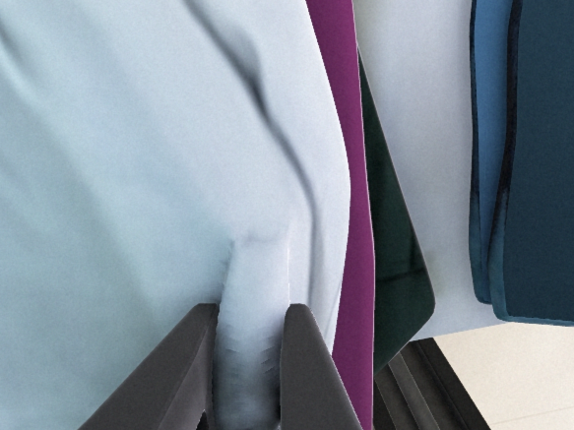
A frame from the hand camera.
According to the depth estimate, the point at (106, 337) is 10 cm from the camera.
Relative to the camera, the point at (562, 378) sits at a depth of 143 cm.
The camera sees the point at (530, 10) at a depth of 24 cm.
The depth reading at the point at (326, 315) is 12 cm.
